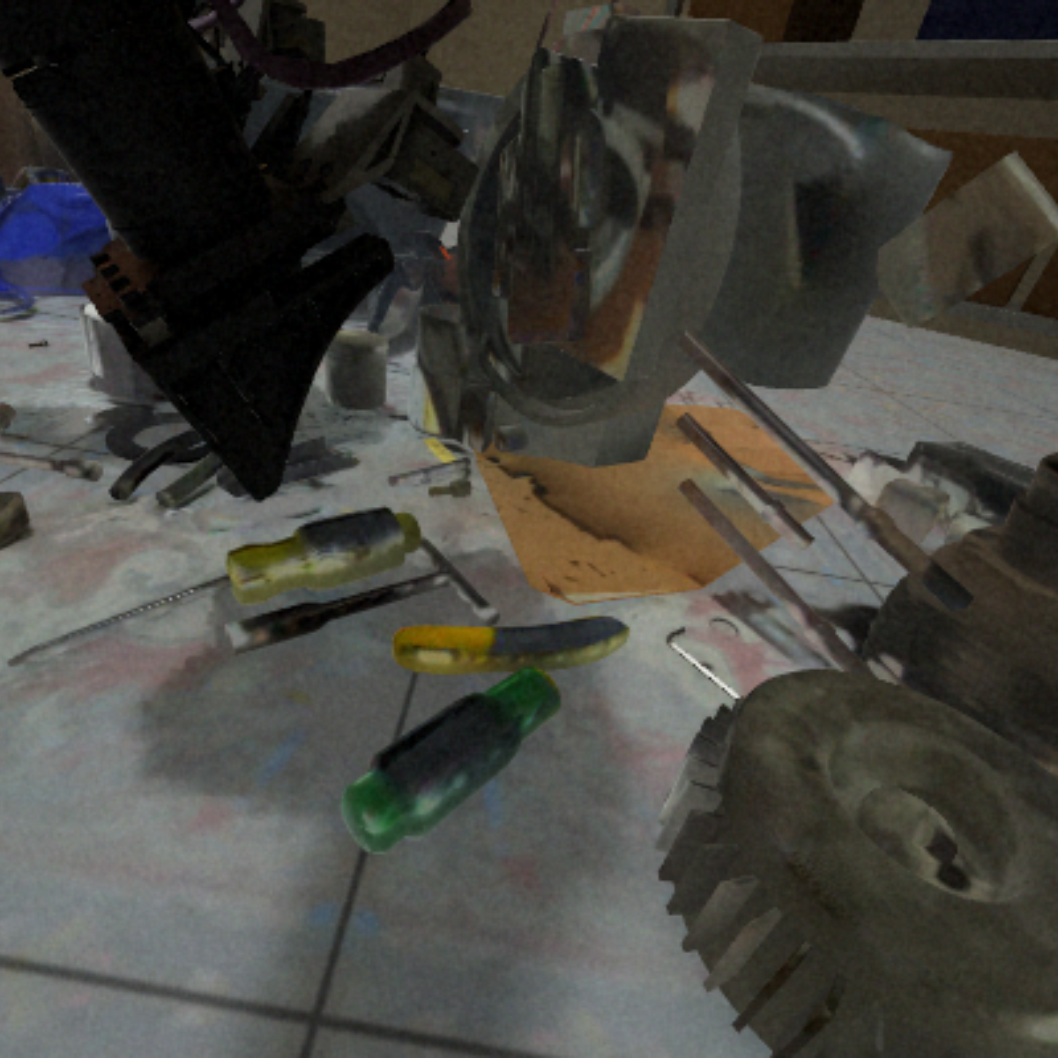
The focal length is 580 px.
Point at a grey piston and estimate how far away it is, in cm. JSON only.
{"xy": [353, 358], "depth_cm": 52.5}
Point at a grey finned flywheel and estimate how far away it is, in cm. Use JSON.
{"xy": [866, 818], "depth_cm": 18.4}
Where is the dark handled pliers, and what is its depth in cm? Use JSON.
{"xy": [138, 469], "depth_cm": 38.2}
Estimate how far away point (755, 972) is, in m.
0.177
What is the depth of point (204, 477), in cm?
39.1
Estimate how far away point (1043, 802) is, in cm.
18.4
